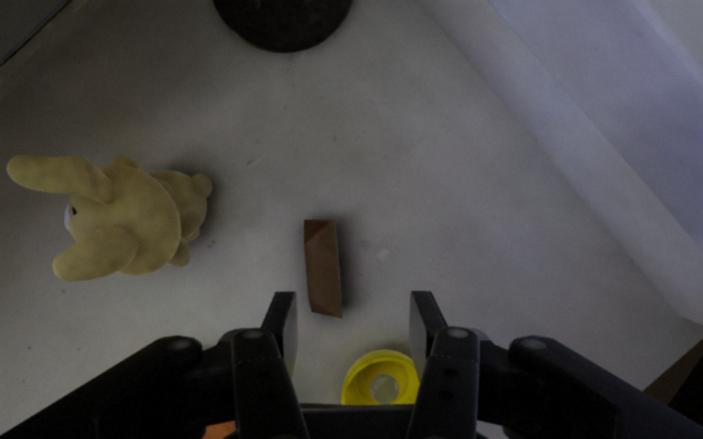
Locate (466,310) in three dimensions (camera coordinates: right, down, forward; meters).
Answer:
(0.080, 0.064, 0.347)

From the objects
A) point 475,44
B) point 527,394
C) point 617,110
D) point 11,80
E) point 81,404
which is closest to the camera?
point 81,404

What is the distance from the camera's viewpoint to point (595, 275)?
1.139ft

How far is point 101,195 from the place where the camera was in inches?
8.88

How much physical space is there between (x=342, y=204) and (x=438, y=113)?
8.8 centimetres

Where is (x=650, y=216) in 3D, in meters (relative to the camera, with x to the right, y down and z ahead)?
(0.167, -0.002, 0.277)

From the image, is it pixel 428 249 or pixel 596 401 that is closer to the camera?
pixel 596 401

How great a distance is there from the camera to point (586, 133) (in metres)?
0.269

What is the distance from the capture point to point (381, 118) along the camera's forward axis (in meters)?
0.333

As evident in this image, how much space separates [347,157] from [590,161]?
0.490ft

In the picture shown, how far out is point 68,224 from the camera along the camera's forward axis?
24.4 centimetres

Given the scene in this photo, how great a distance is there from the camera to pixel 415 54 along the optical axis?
1.084 ft

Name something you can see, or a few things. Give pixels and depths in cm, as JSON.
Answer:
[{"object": "flat clear glass drop", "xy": [380, 388], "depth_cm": 33.2}, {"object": "cream bunny toy", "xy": [138, 230], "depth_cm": 24.3}]

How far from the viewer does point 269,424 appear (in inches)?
3.48

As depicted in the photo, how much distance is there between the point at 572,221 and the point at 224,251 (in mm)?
240

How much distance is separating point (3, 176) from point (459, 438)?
0.355 metres

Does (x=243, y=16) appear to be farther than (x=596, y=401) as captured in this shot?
Yes

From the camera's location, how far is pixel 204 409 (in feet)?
0.418
